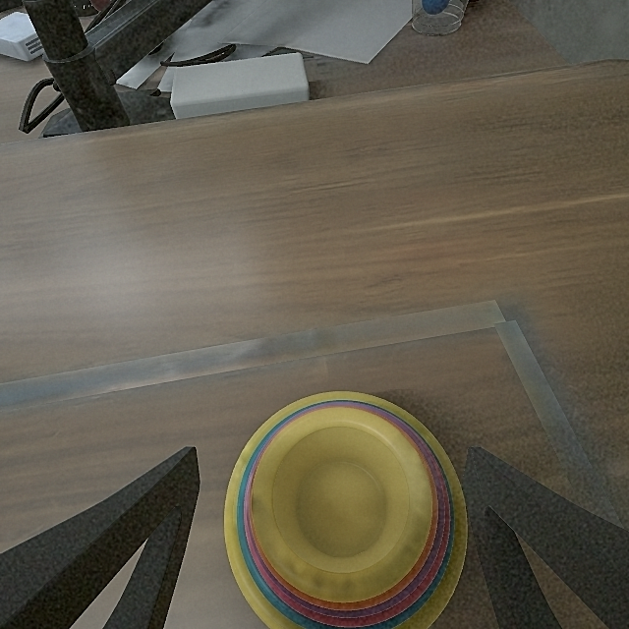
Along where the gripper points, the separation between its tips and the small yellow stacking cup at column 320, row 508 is 24 mm.
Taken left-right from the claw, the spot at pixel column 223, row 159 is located 86 mm to the left.
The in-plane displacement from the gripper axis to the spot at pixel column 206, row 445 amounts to 61 mm to the left and 61 mm down.
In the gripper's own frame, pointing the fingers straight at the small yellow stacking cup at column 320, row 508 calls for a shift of 2 mm to the left and 41 mm down.
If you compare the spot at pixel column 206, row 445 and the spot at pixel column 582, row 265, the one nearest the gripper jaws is the spot at pixel column 206, row 445.
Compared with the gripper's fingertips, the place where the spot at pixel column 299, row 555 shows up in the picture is lower.
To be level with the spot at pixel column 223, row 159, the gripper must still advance 272 mm.
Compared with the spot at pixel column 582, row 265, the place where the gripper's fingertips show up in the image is lower.
